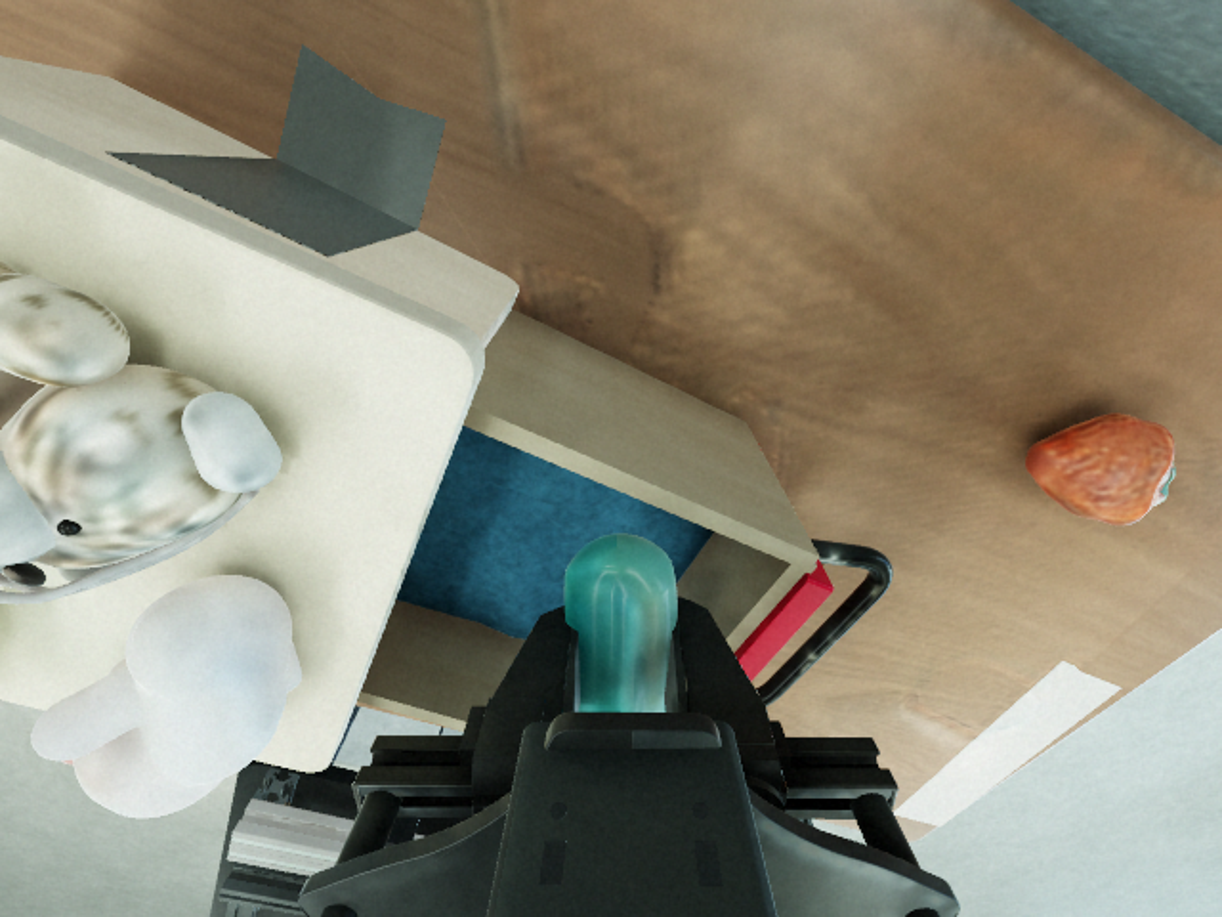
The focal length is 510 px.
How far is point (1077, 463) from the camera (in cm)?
18.8
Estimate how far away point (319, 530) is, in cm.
10.9
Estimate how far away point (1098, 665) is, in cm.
28.0
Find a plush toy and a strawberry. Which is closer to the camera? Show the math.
Plush toy: pixel (197, 675), depth ≈ 9.4 cm
Strawberry: pixel (1077, 474), depth ≈ 18.8 cm
Compare the depths: 9.4 < 18.8
Closer to the camera: plush toy
